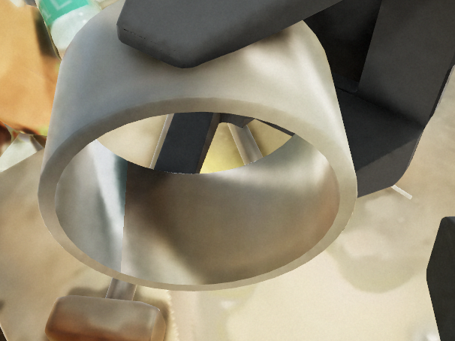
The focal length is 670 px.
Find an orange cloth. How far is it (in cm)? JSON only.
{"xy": [24, 71], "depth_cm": 85.1}
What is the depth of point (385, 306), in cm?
53.6
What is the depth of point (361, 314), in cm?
53.6
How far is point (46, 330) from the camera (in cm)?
54.1
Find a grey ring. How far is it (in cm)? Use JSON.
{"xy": [94, 218], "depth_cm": 13.3}
